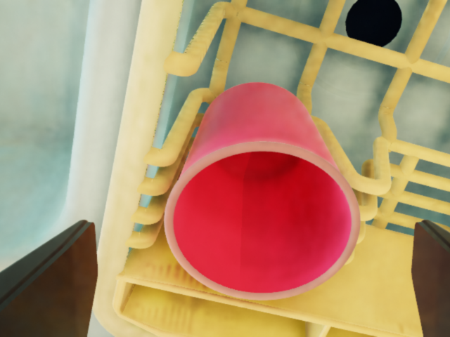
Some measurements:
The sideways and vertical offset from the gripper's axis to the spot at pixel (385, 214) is 1.7in right and 0.6in down.
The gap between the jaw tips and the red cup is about 1.5in.
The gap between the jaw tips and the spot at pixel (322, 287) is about 2.1in.
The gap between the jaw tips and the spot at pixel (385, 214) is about 3.2in.
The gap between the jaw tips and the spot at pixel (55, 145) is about 4.2in.
